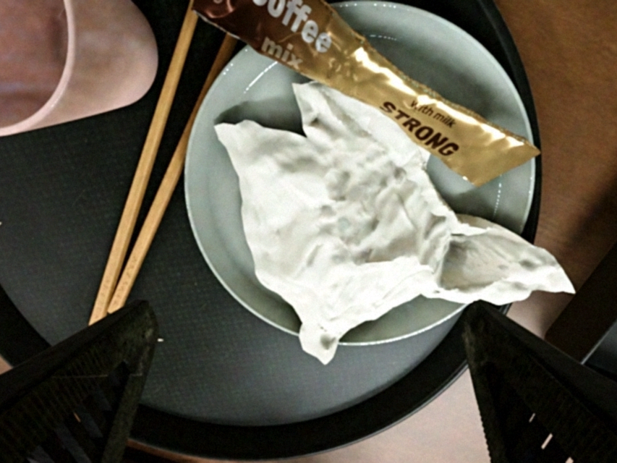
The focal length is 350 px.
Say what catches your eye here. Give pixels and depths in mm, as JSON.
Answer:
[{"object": "white crumpled tissue", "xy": [348, 262], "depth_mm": 170}, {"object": "wooden chopstick", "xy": [160, 118], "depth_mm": 193}]

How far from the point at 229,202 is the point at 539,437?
178mm

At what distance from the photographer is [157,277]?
234mm

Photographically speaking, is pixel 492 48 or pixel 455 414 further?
pixel 455 414

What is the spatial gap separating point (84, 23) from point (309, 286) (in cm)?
13.7

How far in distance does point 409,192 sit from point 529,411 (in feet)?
0.42

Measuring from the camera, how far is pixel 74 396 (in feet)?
0.23

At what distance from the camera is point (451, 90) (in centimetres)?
18.3

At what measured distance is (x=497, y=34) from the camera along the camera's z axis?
0.531 feet

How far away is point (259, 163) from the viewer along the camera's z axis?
0.569 ft

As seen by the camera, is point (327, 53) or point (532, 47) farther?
point (532, 47)

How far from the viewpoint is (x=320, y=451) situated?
253mm

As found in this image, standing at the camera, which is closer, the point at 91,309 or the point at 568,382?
the point at 568,382

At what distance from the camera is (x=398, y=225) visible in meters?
0.18

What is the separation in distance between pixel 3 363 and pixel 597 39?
0.44 m

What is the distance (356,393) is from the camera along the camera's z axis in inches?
10.17

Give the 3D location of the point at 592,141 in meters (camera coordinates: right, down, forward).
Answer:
(0.163, -0.052, 0.197)

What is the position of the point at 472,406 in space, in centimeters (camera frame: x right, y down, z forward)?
(12.5, 13.3, 26.4)
